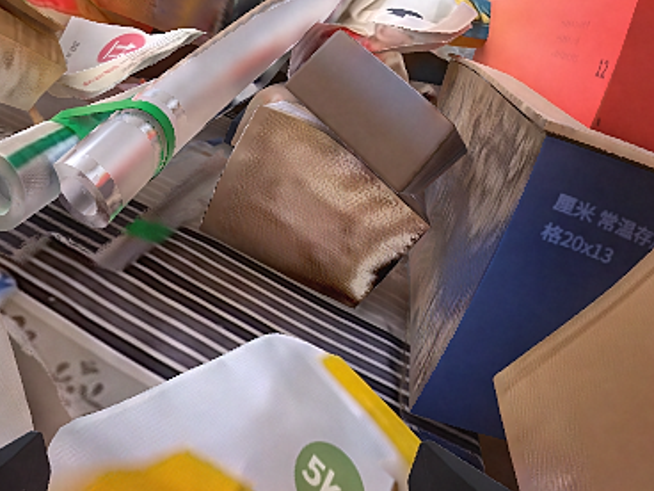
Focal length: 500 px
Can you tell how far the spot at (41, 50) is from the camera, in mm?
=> Roughly 411 mm
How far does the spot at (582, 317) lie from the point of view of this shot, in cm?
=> Roughly 23.7 cm
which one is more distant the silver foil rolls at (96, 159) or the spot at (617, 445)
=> The silver foil rolls at (96, 159)
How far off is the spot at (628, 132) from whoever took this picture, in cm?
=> Roughly 28.6 cm
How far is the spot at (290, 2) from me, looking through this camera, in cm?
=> Roughly 52.6 cm
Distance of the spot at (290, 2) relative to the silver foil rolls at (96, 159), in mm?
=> Roughly 323 mm
